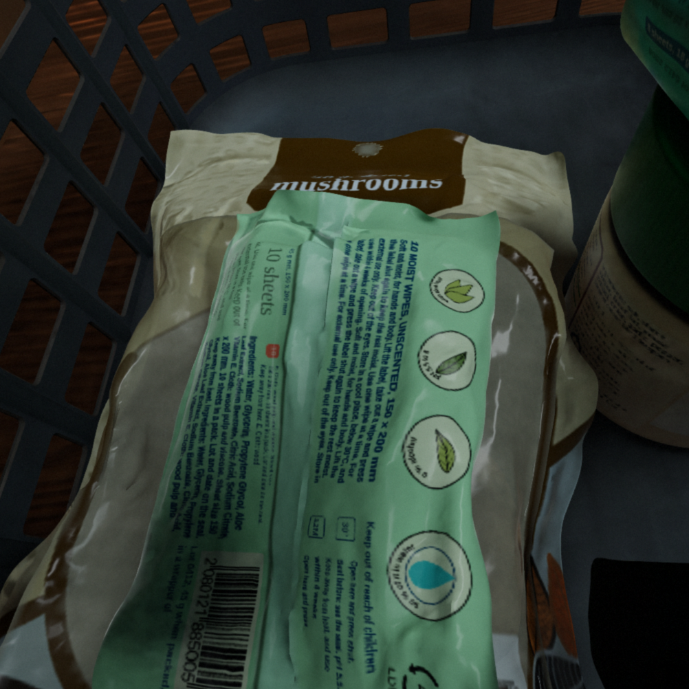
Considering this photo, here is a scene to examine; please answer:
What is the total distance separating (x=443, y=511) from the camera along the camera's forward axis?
90 mm

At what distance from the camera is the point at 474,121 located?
0.218 metres

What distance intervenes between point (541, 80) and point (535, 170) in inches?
2.95

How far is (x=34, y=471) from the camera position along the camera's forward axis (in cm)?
13.0

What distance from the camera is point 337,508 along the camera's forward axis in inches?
3.84

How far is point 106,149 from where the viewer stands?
290 mm

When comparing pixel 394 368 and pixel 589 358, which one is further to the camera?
pixel 589 358

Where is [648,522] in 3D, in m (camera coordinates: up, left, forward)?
(-0.048, -0.082, 0.135)

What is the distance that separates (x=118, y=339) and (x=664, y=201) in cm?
15.5

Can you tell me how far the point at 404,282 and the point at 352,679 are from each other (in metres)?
0.078

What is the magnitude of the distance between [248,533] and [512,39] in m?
0.227

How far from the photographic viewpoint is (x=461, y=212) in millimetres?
142

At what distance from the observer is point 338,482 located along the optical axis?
9.9 cm

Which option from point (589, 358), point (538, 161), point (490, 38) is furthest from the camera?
point (490, 38)

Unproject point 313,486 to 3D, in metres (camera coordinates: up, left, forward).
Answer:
(-0.030, 0.006, 0.104)

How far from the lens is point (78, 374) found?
21.8cm

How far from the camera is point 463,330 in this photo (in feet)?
0.351

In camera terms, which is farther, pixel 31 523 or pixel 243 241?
pixel 31 523

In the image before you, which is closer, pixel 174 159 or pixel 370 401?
pixel 370 401

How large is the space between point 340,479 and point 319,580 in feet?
0.063

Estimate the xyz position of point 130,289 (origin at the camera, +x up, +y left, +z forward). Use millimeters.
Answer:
(19, 75, 176)

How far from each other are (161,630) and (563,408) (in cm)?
10.0

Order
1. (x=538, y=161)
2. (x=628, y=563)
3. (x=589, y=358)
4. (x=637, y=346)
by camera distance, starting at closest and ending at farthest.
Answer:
(x=628, y=563), (x=637, y=346), (x=589, y=358), (x=538, y=161)
